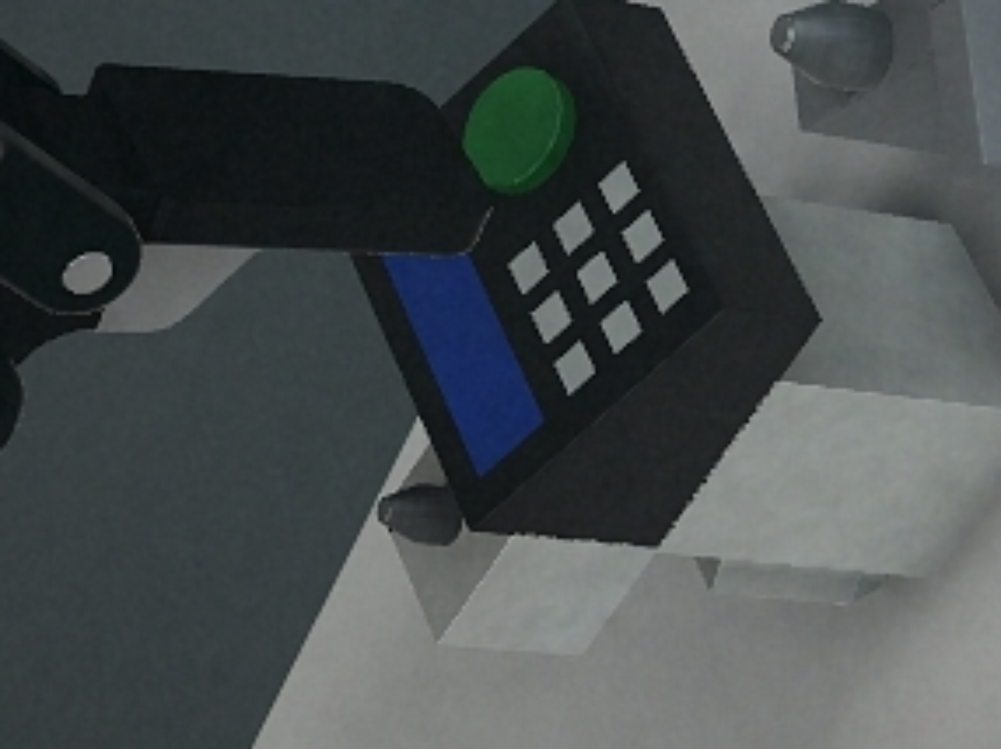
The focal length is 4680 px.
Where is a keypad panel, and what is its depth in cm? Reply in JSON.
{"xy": [792, 456], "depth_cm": 54.7}
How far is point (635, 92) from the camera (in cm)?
54.5
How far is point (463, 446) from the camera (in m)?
0.539
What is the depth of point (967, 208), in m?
0.580
